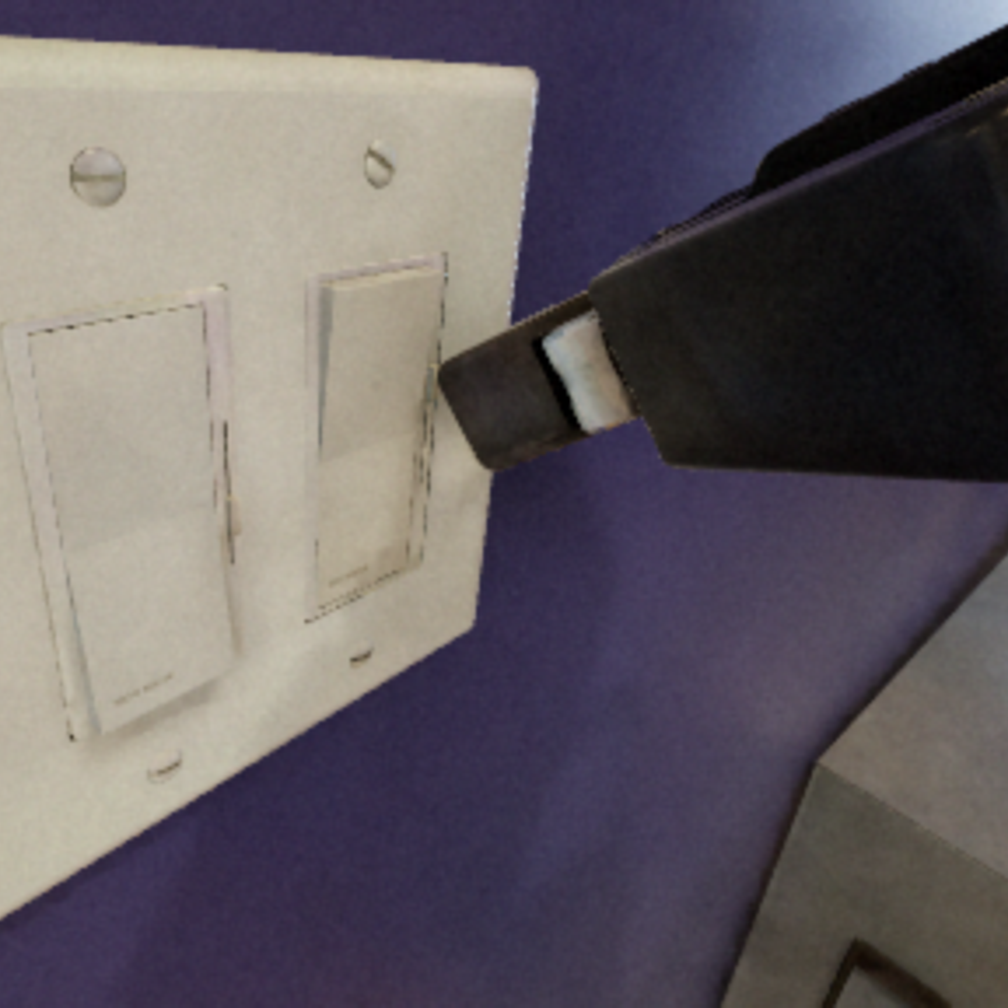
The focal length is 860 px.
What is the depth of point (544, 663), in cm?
25.8
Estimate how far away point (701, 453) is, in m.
0.10
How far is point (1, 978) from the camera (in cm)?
15.0
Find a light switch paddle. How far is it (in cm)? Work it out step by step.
Position in the image: (103, 428)
Edges: (59, 533), (216, 508)
Apparent size = sqrt((216 - 59)^2 + (533 - 508)^2) = 159 px
Actual size ≈ 2.3 cm
Depth = focal length * actual size / apparent size = 860 * 2.3 / 159 = 12.4 cm
